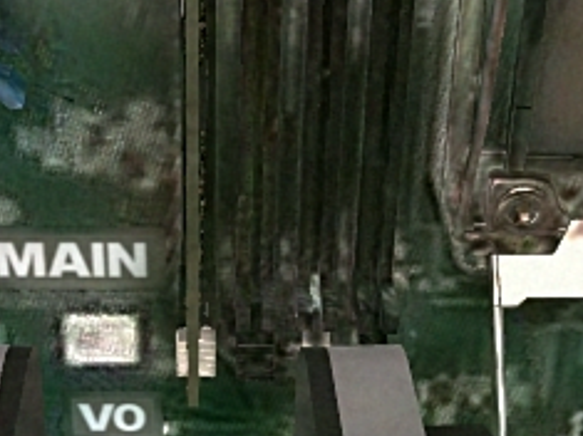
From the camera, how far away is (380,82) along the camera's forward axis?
221 millimetres

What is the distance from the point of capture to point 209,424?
266mm

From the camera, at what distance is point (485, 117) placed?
0.20 metres

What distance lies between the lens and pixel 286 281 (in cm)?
24.8

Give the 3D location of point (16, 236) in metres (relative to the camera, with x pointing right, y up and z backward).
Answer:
(-0.048, -0.003, -0.241)

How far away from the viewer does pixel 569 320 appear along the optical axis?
25.5 centimetres

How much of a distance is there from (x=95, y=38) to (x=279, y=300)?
6.0cm

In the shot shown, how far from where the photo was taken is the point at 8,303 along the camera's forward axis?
9.78 inches

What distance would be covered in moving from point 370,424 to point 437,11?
0.464 feet

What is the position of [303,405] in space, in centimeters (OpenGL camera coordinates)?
(0.1, -1.2, -9.4)

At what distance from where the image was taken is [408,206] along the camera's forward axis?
240mm

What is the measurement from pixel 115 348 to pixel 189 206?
0.208 ft

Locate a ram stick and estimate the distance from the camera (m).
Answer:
(189, 159), 0.195 m

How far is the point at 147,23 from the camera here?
21.9 centimetres
